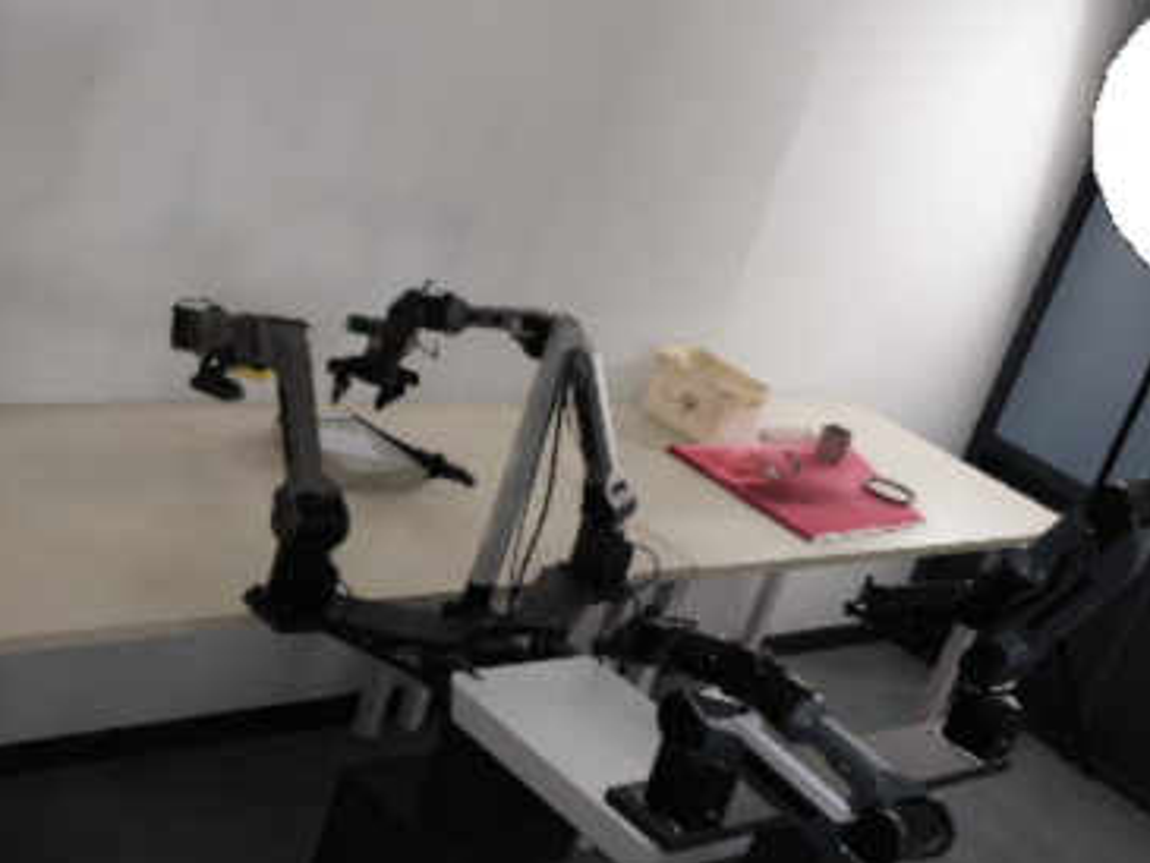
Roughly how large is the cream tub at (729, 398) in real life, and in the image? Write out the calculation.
Actual size ≈ 25.0 cm
Edges: (652, 372), (757, 424)
Size in the image = √((757 - 652)² + (424 - 372)²) = 117 px
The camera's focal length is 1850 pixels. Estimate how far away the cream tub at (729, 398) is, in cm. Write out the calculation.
Depth = focal length × actual size / size in the image = 1850 × 25.0 / 117 = 395.3 cm
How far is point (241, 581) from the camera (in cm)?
269.0
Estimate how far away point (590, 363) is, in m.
2.89
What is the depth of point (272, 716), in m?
3.79
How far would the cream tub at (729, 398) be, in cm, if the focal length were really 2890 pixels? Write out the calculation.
Depth = focal length × actual size / size in the image = 2890 × 25.0 / 117 = 617.5 cm
